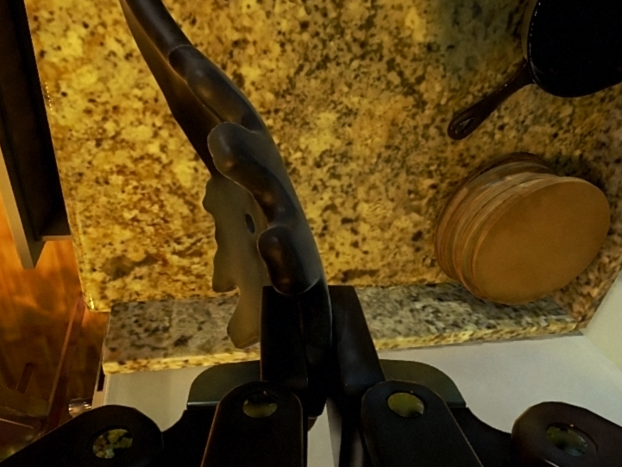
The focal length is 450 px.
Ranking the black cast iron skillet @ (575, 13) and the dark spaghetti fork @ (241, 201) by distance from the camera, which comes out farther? black cast iron skillet
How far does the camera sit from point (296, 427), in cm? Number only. 5.7
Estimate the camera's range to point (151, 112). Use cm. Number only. 43.7
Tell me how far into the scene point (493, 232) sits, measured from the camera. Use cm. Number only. 52.8
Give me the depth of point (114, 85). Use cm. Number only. 41.4
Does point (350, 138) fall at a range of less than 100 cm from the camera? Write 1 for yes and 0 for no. 1
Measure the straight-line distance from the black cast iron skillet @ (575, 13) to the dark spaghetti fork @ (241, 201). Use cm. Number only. 51.6
